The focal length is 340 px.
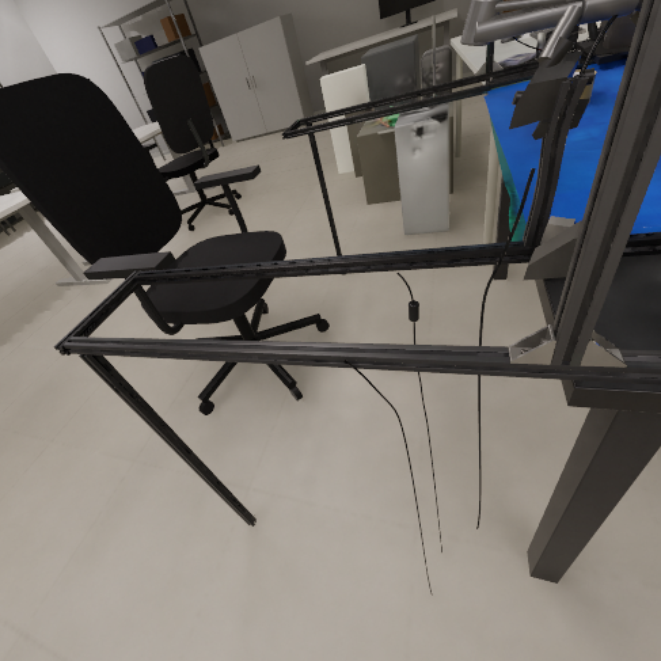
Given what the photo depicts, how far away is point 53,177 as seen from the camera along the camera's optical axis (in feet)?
2.88

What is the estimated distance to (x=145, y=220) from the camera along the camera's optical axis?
3.742ft

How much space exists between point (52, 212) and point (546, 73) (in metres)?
1.12

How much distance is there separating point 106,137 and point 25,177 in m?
0.32

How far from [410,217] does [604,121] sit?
1.23 metres

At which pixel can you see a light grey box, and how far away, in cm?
[417,183], 175.1 cm

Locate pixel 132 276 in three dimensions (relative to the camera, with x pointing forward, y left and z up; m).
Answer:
(0.631, 0.391, 0.108)

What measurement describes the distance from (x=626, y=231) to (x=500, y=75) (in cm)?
121.8

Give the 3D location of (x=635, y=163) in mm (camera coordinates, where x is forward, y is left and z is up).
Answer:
(199, -162, 91)

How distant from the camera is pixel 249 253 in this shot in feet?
3.91

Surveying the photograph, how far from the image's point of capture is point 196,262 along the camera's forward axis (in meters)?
1.24

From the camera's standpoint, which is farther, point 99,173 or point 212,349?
point 99,173

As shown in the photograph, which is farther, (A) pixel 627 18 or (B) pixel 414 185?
(B) pixel 414 185

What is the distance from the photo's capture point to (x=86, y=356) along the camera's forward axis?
50.1cm

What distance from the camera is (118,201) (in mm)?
1052

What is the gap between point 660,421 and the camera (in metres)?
0.39

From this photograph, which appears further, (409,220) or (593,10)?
(409,220)

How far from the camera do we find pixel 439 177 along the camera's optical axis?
5.600 ft
